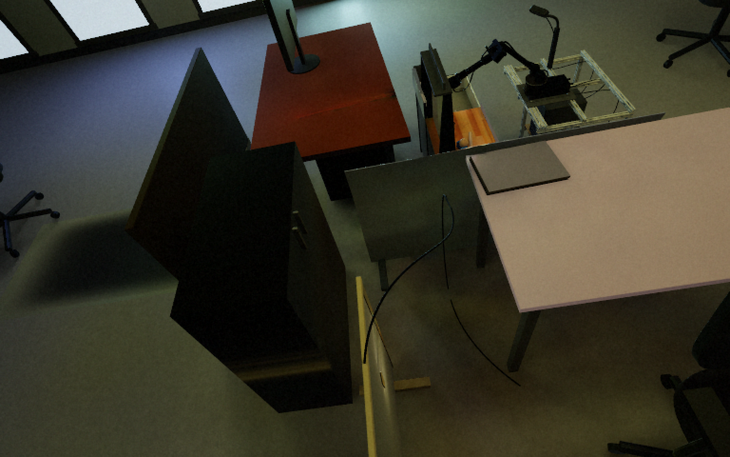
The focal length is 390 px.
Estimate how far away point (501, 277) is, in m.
2.032
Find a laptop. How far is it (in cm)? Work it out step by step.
Location: (528, 160)
Edge pixels: (477, 175), (558, 159)
Span in the image = √((558 - 477)² + (175 - 159)²) = 83 px
Physical span ≈ 31.0 cm
Depth = focal length · physical span / span in the image = 390 · 31.0 / 83 = 145.7 cm
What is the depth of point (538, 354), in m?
1.769
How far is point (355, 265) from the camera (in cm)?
223.8
